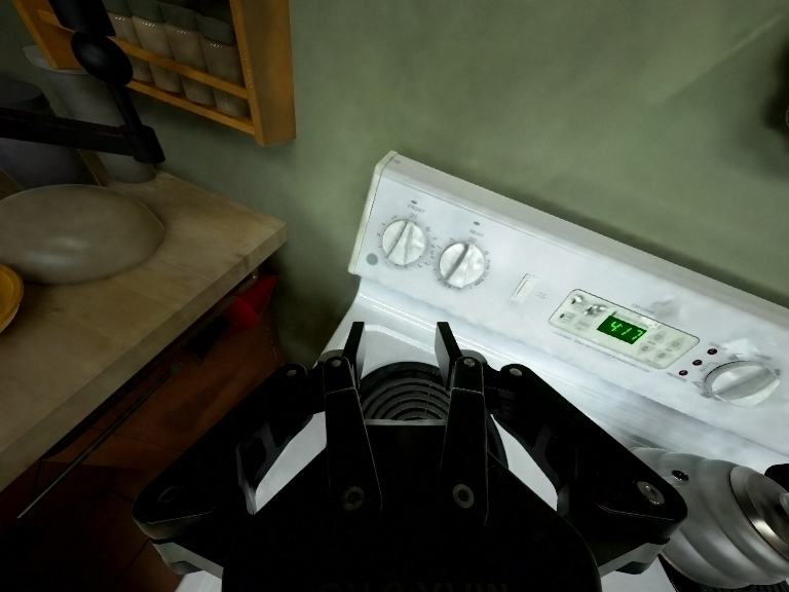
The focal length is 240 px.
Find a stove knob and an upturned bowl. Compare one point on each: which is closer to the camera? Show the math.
Stove knob: pixel (409, 248), depth ≈ 28.3 cm
Upturned bowl: pixel (96, 216), depth ≈ 35.3 cm
Depths: 28.3 < 35.3
Answer: stove knob
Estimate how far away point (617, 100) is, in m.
0.260
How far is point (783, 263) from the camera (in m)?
0.312
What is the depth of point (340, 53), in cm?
30.7
